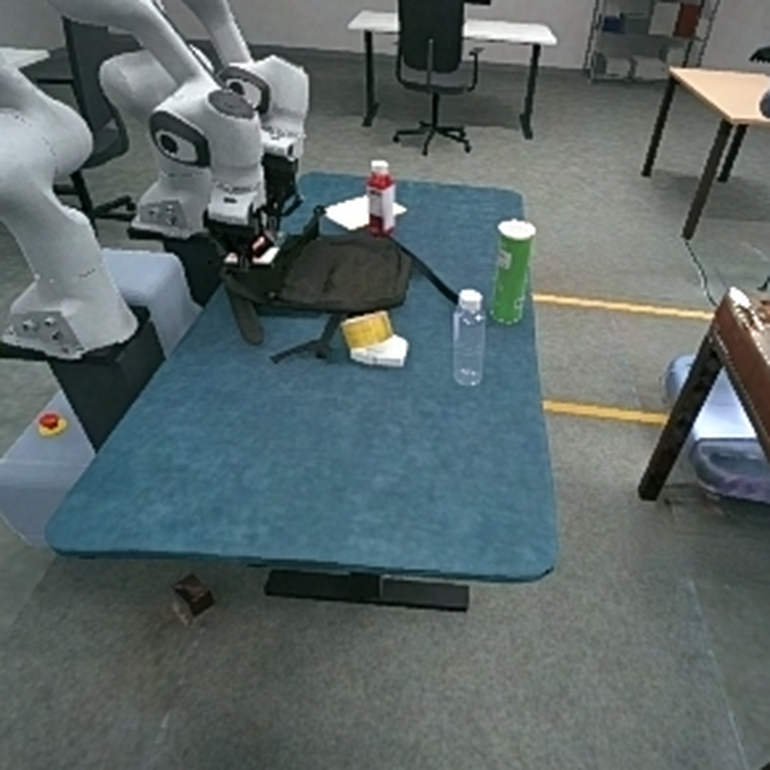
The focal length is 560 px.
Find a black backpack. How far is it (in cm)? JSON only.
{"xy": [333, 286], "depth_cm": 120.6}
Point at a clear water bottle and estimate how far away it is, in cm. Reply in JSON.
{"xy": [473, 365], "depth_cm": 101.6}
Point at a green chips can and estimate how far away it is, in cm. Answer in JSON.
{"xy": [515, 254], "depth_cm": 111.2}
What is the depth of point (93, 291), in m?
0.989
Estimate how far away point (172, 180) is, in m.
1.330
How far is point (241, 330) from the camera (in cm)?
112.7
